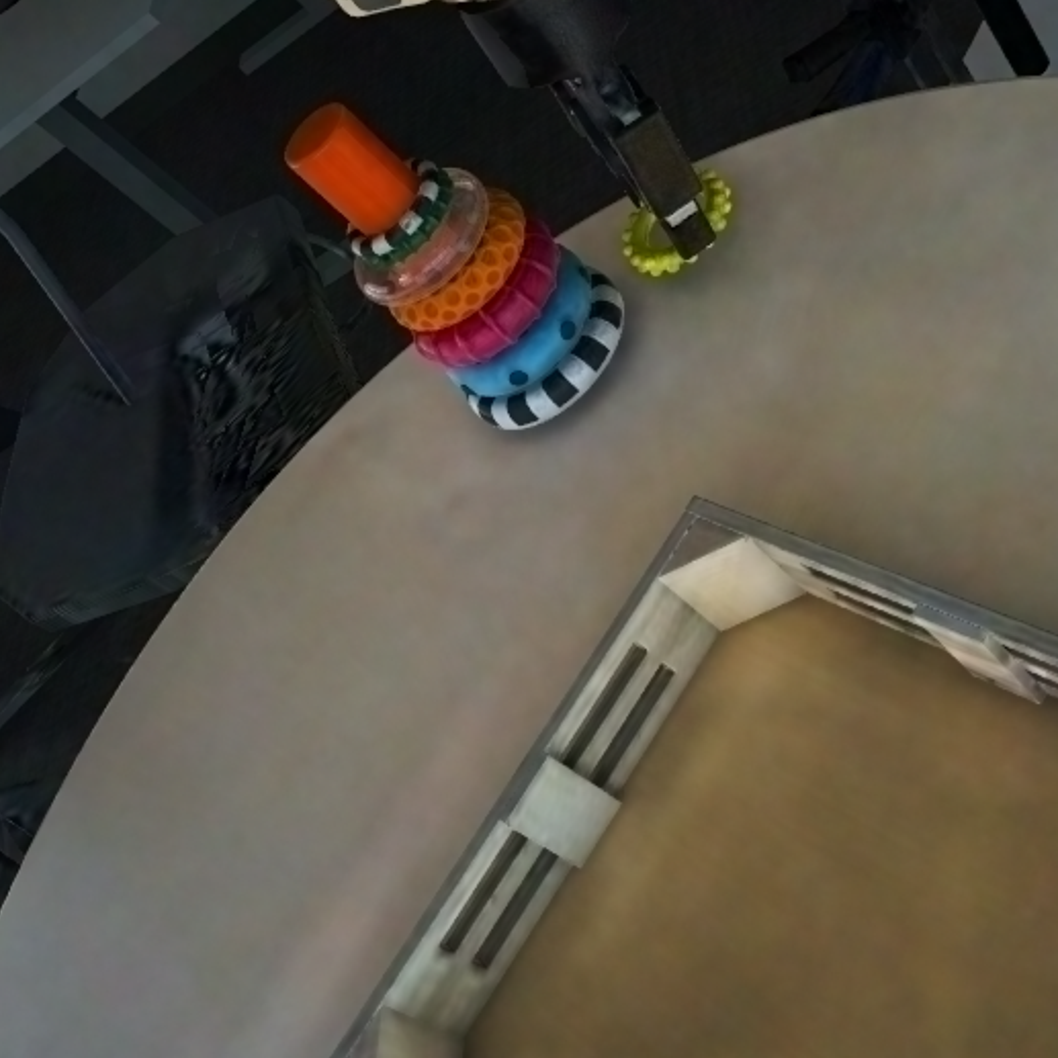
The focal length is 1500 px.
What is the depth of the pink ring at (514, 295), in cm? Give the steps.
True size: about 8.7 cm
Edge pixels: (438, 362), (554, 243)
Size in pixels = sqrt((554 - 438)^2 + (362 - 243)^2) = 166 px
Distance = focal length * true size / size in pixels = 1500 * 8.7 / 166 = 78.6 cm
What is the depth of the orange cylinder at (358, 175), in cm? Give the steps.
True size: about 6.6 cm
Edge pixels: (302, 122), (402, 216)
Size in pixels = sqrt((402 - 302)^2 + (216 - 122)^2) = 137 px
Distance = focal length * true size / size in pixels = 1500 * 6.6 / 137 = 72.3 cm
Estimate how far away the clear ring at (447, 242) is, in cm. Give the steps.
True size: about 8.2 cm
Edge pixels: (370, 299), (483, 186)
Size in pixels = sqrt((483 - 370)^2 + (299 - 186)^2) = 160 px
Distance = focal length * true size / size in pixels = 1500 * 8.2 / 160 = 76.9 cm
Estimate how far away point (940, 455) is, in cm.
64.7
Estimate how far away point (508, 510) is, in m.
0.803
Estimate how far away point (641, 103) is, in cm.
70.5
